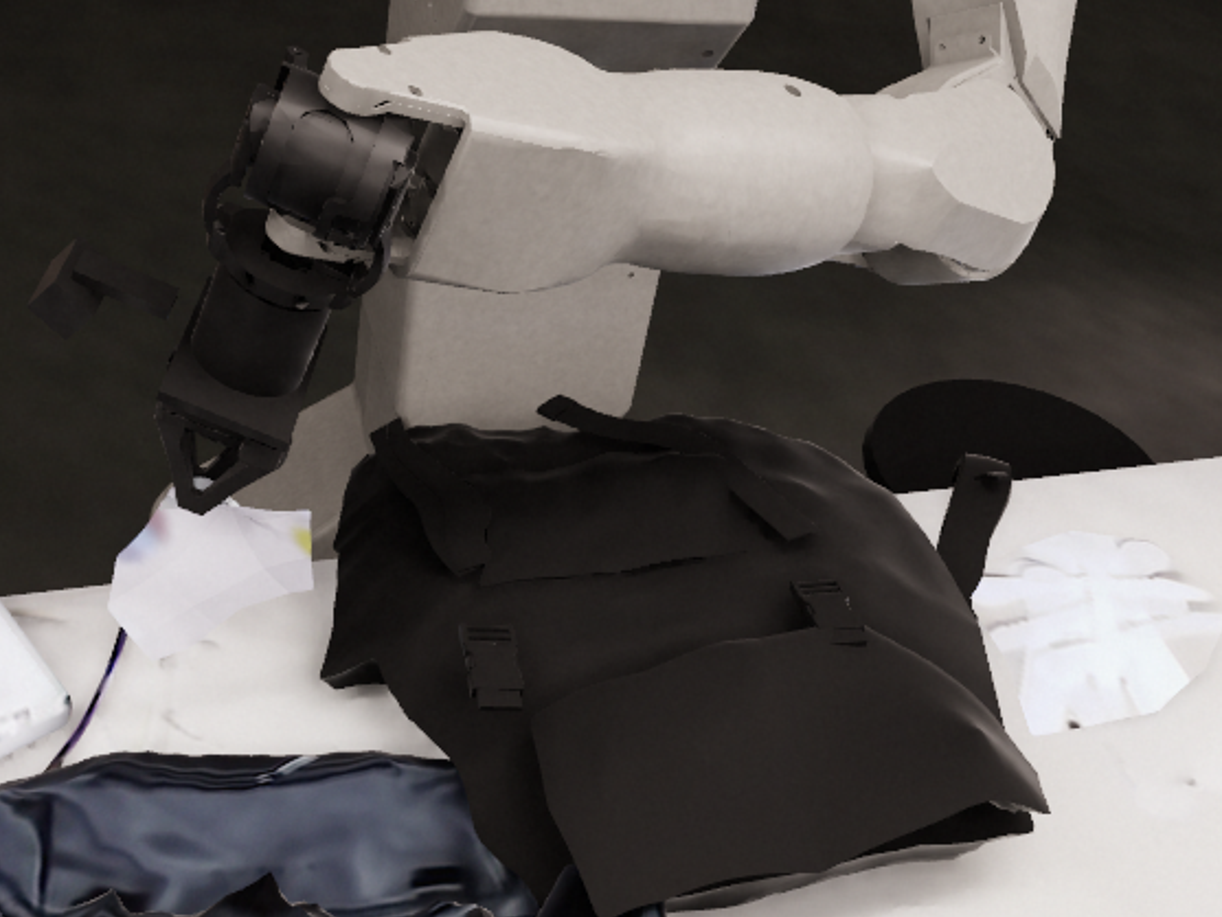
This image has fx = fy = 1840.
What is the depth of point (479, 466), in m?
1.199
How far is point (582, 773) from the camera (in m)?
0.987
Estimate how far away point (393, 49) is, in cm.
81.9
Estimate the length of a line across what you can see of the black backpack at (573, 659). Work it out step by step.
True span ≈ 42.8 cm
Edges: (331, 687), (975, 613)
Apparent span = √((975 - 331)² + (687 - 613)²) = 648 px
